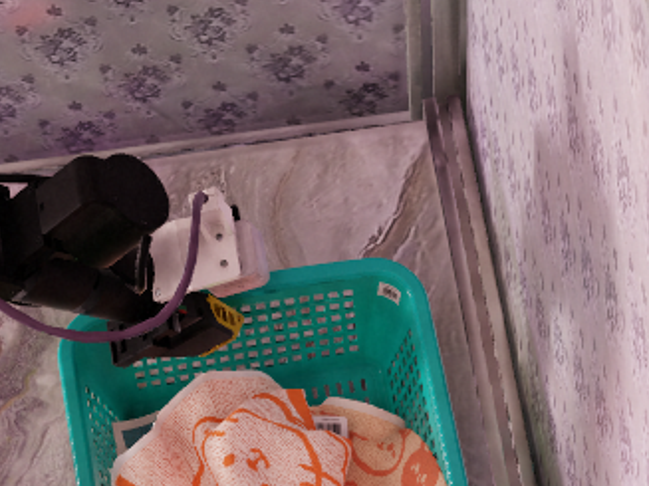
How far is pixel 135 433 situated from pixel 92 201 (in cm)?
29.6

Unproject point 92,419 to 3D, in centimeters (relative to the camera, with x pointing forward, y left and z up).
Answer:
(189.5, 16.4, -12.5)

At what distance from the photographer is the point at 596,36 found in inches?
55.31

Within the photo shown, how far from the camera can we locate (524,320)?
77.33 inches

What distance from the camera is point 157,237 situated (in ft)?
6.019

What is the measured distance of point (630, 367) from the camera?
145.6 cm

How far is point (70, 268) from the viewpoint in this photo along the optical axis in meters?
1.778

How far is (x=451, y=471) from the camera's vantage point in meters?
1.845

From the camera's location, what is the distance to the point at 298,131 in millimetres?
2198

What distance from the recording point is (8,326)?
206.1 cm

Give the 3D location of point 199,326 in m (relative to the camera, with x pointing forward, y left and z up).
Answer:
(1.854, 0.086, -0.057)

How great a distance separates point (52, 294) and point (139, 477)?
0.554 feet

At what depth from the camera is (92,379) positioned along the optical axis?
191.9 centimetres

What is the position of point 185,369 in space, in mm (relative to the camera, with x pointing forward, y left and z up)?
(1965, 101, -93)
